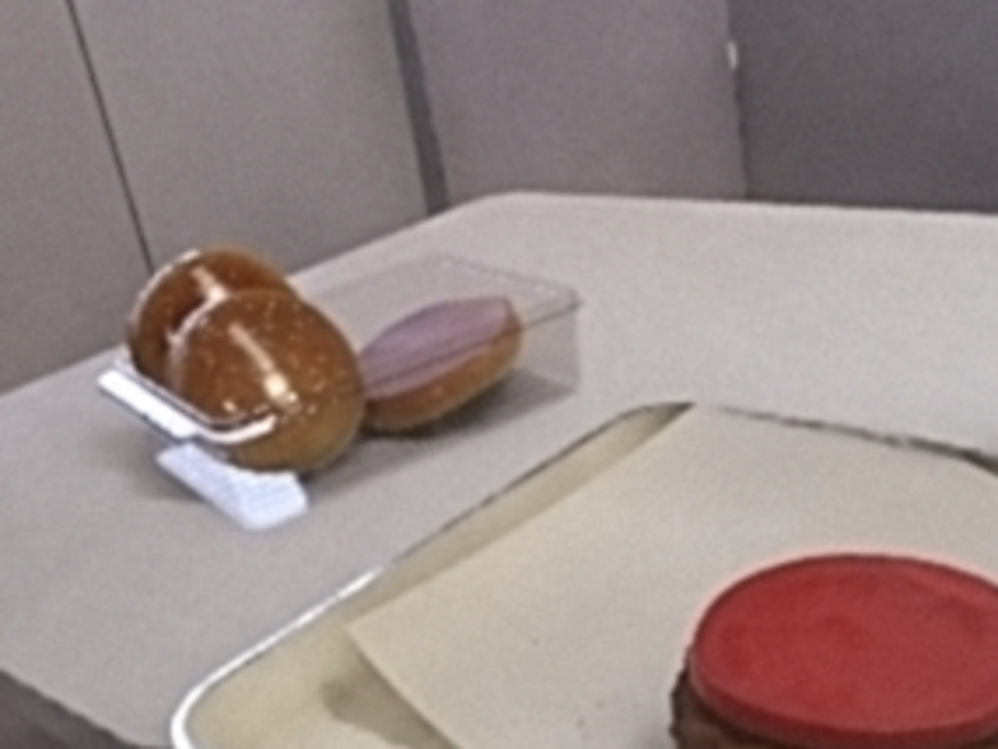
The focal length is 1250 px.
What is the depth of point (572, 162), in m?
1.279
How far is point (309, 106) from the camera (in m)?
1.300
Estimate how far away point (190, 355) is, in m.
0.548
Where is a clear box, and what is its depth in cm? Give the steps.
Position in the image: (484, 386)
Edges: (154, 455), (577, 314)
Size in pixels = sqrt((577 - 154)^2 + (455 - 314)^2) = 446 px
Physical size: about 20.9 cm
Distance from the camera = focal length * physical size / size in pixels = 1250 * 20.9 / 446 = 58.6 cm
